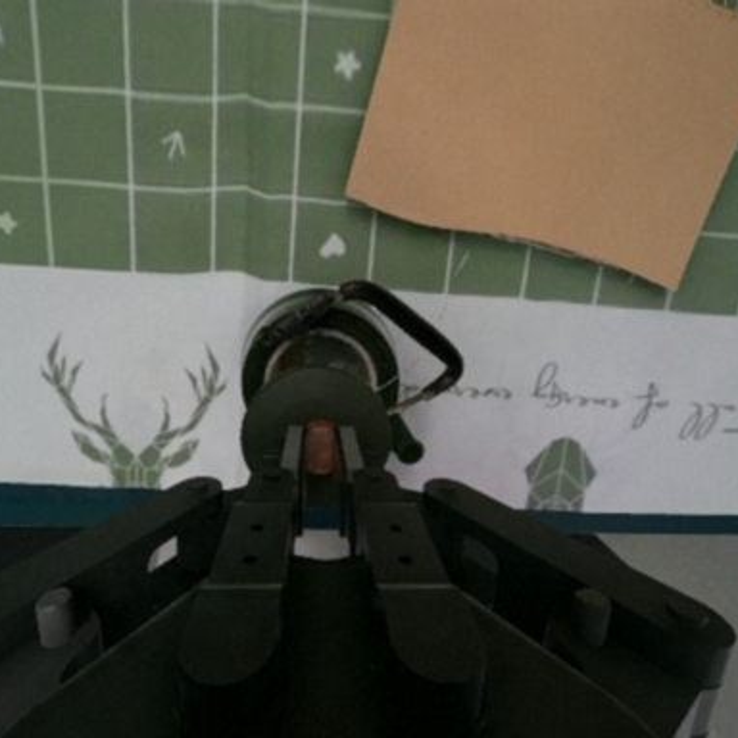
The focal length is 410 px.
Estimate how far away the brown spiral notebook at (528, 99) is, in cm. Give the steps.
True size ≈ 20.5 cm
Endpoints: (380, 60), (733, 154)
Size in pixels = √((733 - 380)² + (154 - 60)²) = 365 px
Depth = focal length · true size / size in pixels = 410 · 20.5 / 365 = 23.0 cm
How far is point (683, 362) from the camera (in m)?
0.270
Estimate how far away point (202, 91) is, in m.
0.230
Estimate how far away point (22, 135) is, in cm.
23.3
